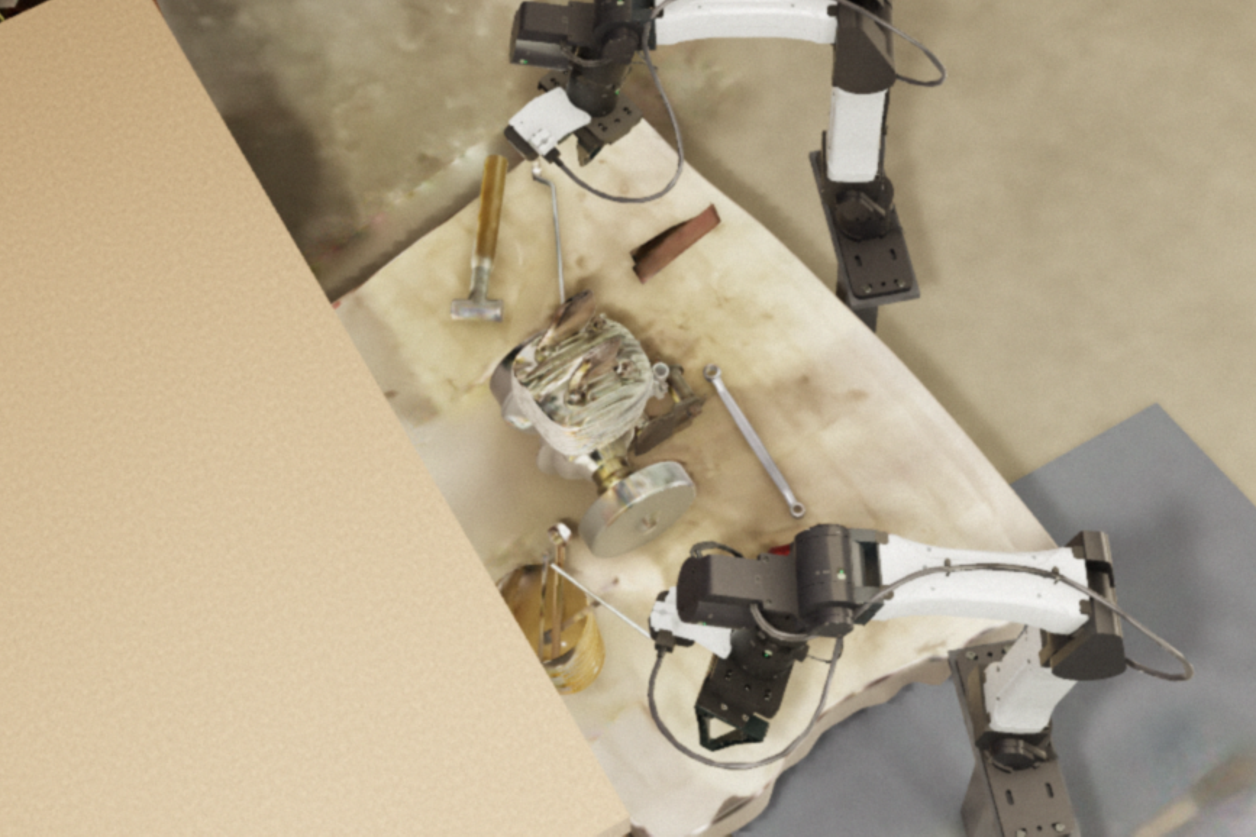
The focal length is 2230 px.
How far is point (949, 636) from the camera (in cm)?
233.3
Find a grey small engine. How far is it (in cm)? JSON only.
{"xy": [587, 436], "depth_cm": 228.1}
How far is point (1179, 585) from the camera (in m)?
2.686
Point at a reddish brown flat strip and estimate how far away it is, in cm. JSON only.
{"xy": [654, 254], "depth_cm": 259.4}
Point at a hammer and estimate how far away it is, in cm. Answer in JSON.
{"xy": [490, 222], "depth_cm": 263.0}
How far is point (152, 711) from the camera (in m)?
1.692
